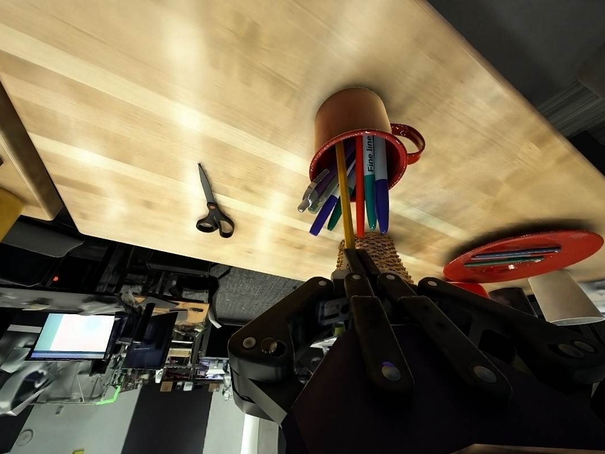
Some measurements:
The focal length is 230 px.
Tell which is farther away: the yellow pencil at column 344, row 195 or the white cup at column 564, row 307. white cup
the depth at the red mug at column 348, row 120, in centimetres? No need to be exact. 20
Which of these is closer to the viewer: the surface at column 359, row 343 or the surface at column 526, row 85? surface at column 359, row 343
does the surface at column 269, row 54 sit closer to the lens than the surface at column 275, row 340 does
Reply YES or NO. NO
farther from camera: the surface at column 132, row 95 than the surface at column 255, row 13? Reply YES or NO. YES
